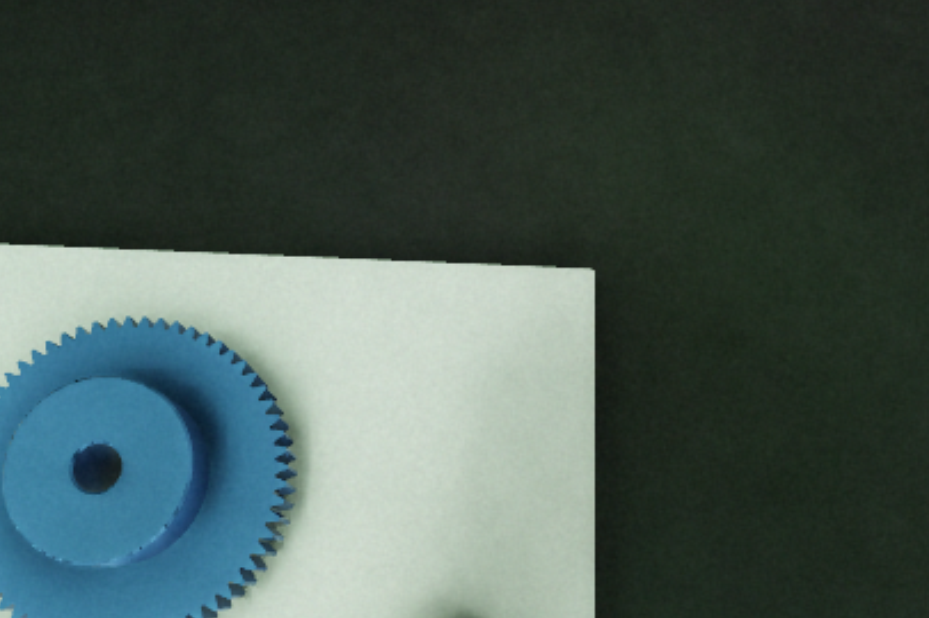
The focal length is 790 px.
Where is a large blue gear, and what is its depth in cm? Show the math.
Location: (152, 474)
Endpoints: (0, 609), (246, 363)
Span in the image = √((246 − 0)² + (609 − 363)²) = 348 px
Real span ≈ 6.2 cm
Depth = focal length × real span / span in the image = 790 × 6.2 / 348 = 14.1 cm
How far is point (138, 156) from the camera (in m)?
0.180
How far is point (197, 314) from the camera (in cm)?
16.4
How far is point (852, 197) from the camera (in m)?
0.176
